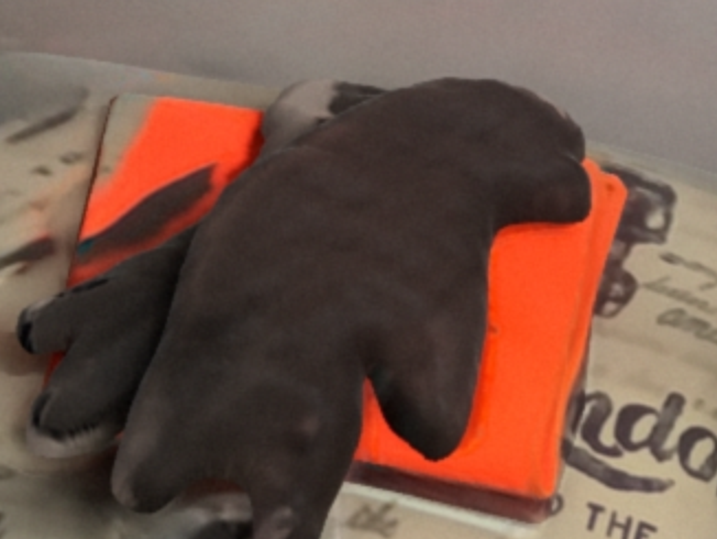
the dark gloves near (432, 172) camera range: 829 mm
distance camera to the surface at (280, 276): 788 mm
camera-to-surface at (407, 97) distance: 852 mm
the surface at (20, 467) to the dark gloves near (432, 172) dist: 193 mm
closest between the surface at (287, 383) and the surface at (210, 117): the surface at (287, 383)
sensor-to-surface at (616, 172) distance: 909 mm
